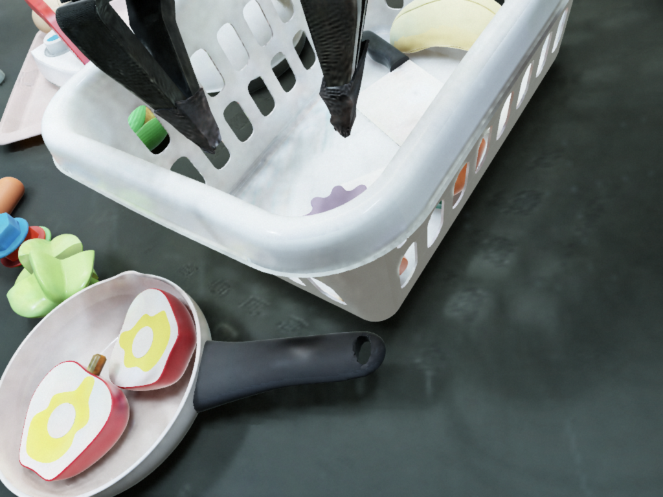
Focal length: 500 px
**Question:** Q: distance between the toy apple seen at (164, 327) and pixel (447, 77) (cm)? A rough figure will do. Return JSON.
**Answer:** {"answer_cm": 24}

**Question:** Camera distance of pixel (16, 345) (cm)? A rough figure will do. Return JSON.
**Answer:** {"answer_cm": 32}

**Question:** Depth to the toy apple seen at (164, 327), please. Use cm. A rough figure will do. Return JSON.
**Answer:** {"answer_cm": 25}

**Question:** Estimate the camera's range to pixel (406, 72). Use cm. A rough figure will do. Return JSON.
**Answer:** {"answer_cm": 34}

